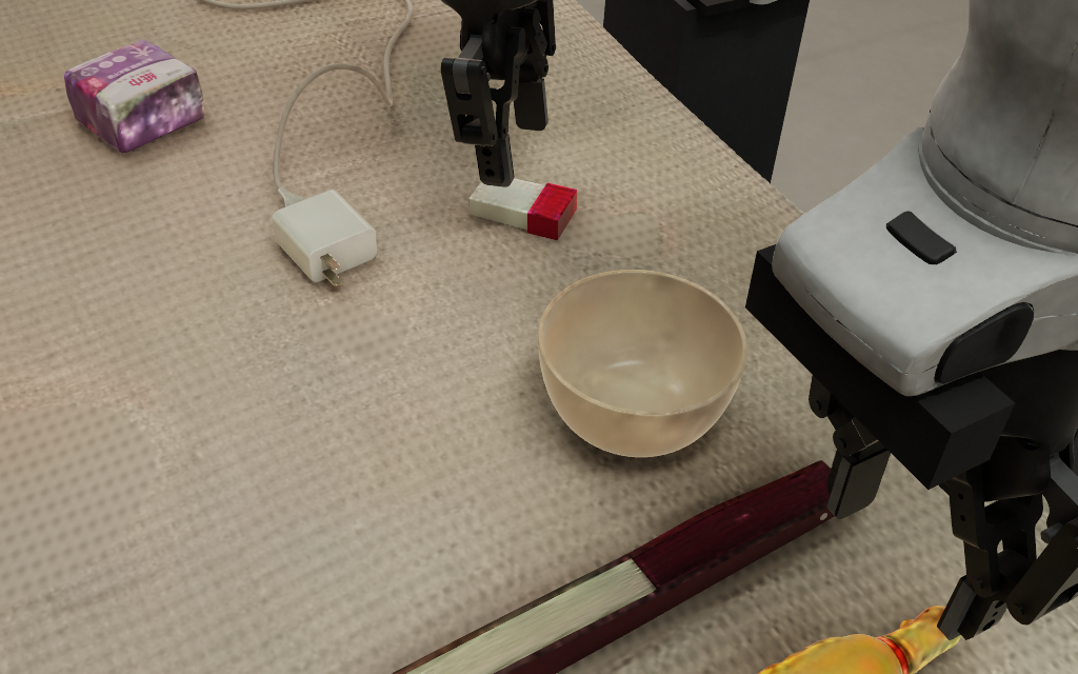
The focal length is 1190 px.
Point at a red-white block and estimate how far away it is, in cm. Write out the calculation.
Pixel: (484, 198)
Opposite edges: (473, 190), (531, 206)
Size in the image = √((531 - 473)² + (206 - 190)²) = 60 px
True size ≈ 4.4 cm
Depth = focal length × true size / size in the image = 1190 × 4.4 / 60 = 87.3 cm
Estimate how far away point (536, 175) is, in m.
0.873
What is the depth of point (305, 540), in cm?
63.0
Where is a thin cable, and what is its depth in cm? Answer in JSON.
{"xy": [298, 91], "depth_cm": 83.4}
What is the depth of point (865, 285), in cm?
34.2
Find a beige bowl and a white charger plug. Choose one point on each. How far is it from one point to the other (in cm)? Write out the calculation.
Beige bowl: at (602, 348), depth ≈ 72.0 cm
White charger plug: at (343, 242), depth ≈ 77.0 cm
Offset across the image ≈ 17.8 cm
Depth offset = 77.0 - 72.0 = 5.0 cm
Total distance = √(offset across the image² + depth offset²) = √(17.8² + 5.0²) = 18.5 cm
